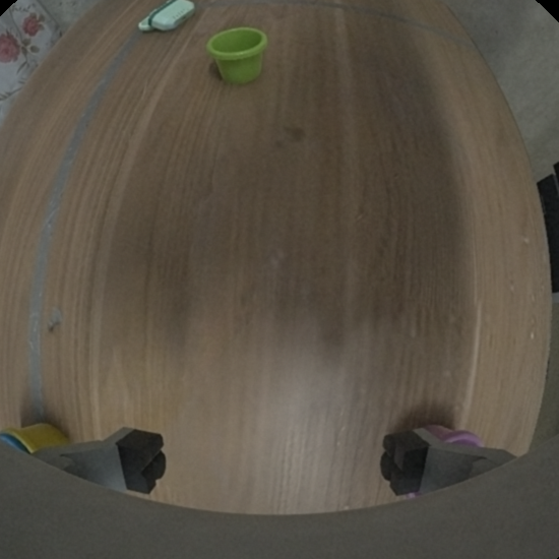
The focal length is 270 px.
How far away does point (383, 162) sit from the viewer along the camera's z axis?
6.87 inches

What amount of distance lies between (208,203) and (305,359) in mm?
117

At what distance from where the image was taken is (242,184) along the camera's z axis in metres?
0.171

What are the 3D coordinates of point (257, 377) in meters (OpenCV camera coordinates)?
(-0.013, 0.059, 0.154)

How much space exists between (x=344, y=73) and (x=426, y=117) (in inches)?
3.27

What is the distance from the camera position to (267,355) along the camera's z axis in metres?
0.156

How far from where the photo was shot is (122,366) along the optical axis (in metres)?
0.154

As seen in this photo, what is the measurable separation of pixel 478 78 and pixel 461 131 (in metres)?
0.134

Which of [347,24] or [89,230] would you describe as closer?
[89,230]

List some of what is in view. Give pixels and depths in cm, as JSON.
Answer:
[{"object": "green cup", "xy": [239, 67], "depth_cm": 16.5}]

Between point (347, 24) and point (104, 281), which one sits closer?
point (104, 281)

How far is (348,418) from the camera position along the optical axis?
0.491ft

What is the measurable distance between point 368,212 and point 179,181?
0.132 m

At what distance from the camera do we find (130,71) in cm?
19.4

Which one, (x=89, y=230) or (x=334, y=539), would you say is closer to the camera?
(x=334, y=539)

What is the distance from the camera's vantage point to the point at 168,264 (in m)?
0.163

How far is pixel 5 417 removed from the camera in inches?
5.60

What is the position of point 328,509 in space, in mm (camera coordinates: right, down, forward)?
(36, 163, 139)
